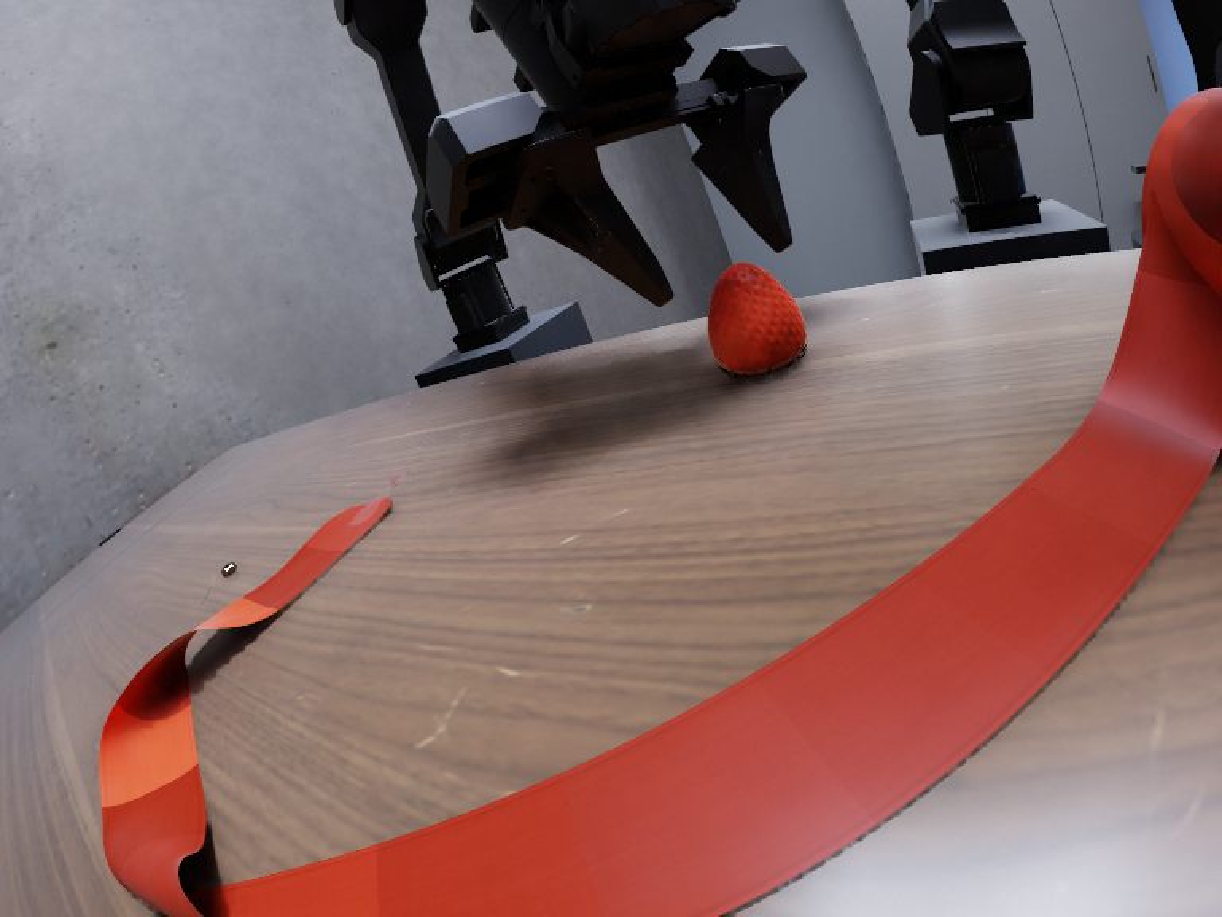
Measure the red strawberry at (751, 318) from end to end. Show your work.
Real size ≈ 4.8 cm
Edge pixels: (734, 264), (770, 374)
Apparent size = √((770 − 734)² + (374 − 264)²) = 116 px
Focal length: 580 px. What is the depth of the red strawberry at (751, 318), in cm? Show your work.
Distance = focal length × real size ÷ apparent size = 580 × 4.8 ÷ 116 = 24.0 cm
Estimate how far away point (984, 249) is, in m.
0.31
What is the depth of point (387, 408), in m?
0.48
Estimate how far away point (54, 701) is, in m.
0.20
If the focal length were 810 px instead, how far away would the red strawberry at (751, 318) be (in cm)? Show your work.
Distance = focal length × real size ÷ apparent size = 810 × 4.8 ÷ 116 = 33.5 cm
